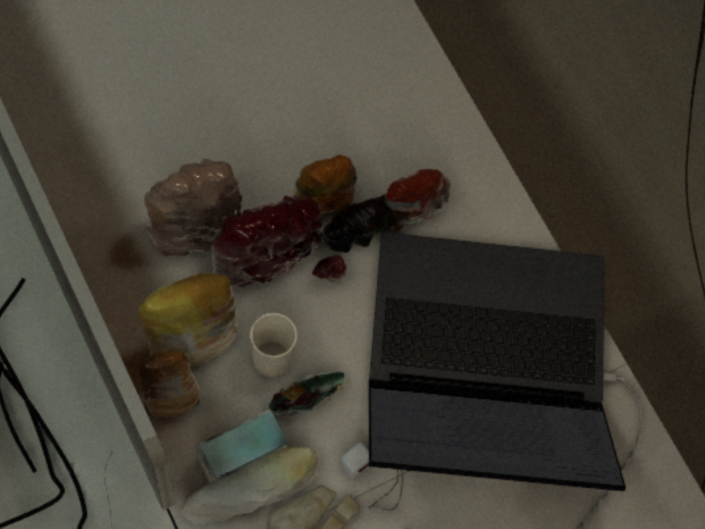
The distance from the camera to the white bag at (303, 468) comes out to 1.85 metres.
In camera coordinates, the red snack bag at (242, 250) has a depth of 1.85 metres.
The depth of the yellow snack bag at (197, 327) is 1.79 metres.
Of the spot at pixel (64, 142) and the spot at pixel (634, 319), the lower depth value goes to the spot at pixel (64, 142).
